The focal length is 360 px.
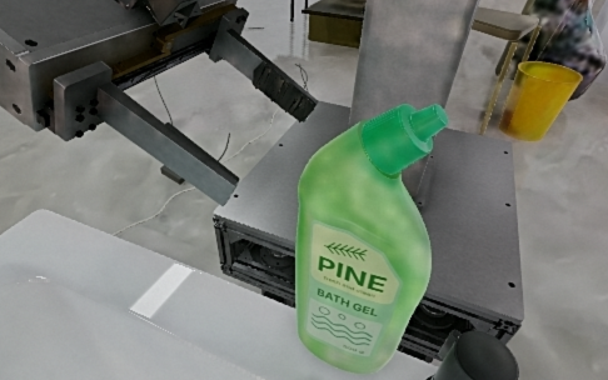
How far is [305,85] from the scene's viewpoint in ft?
6.824

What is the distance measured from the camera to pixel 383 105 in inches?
23.48

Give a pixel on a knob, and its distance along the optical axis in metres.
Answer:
[489, 376], 0.226 metres

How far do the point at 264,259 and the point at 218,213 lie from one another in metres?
0.175

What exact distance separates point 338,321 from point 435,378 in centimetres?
8.1

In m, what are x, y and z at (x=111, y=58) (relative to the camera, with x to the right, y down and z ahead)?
(-0.103, -0.071, 0.189)

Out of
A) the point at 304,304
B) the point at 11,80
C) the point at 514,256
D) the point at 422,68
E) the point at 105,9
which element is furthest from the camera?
the point at 514,256

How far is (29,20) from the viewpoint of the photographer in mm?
158

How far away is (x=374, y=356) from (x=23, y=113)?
28.3cm

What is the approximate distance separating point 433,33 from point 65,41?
1.565 feet

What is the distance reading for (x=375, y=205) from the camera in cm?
19.4

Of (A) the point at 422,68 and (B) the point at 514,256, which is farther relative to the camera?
(B) the point at 514,256

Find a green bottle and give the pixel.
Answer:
(372, 279)

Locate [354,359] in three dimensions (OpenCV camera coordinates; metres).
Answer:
(0.041, 0.138, 0.291)

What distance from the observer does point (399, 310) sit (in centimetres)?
24.5

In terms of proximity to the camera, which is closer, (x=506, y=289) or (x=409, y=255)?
(x=409, y=255)

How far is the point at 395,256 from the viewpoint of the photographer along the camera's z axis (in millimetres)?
213

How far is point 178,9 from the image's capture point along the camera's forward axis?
18.7cm

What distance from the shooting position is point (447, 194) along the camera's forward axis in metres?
0.713
